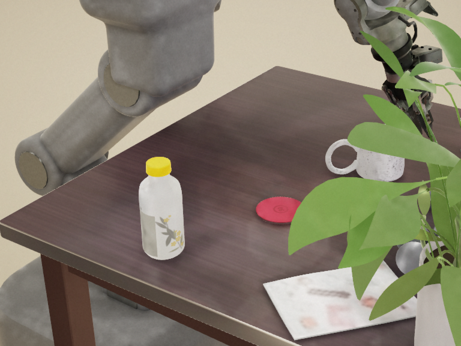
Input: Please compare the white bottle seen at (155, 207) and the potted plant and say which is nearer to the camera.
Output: the potted plant
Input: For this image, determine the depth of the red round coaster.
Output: 4.8 ft
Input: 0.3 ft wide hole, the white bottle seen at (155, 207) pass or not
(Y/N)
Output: Y
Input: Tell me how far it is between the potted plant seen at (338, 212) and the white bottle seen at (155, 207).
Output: 1.7 ft
